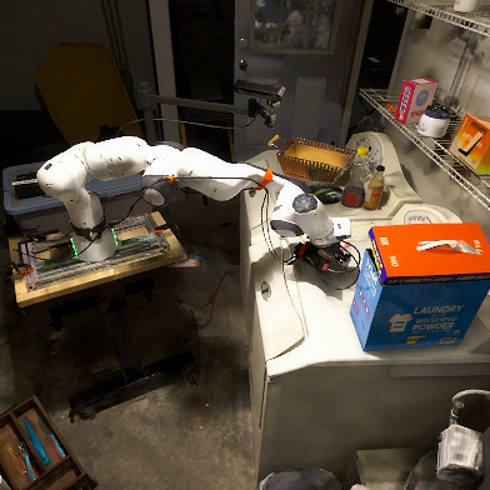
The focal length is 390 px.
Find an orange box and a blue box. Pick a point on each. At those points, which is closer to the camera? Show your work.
Orange box: at (474, 135), depth ≈ 119.2 cm
Blue box: at (434, 279), depth ≈ 93.2 cm
Compare the depths: 93.2 < 119.2
Answer: blue box
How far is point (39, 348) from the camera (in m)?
2.202
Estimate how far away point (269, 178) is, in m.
1.177
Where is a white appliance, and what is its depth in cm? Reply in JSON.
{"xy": [275, 326], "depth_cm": 122.3}
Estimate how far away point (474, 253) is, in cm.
94.9
